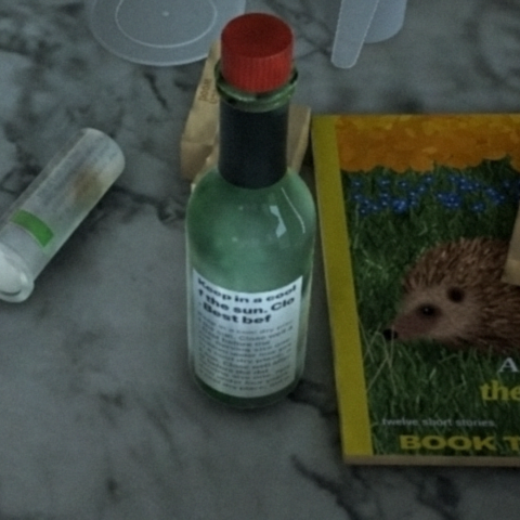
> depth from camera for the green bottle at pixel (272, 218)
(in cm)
Roughly 47.9 centimeters
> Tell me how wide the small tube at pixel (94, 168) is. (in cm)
Roughly 2.9 centimeters
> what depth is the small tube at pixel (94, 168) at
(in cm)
Roughly 61.6 centimeters
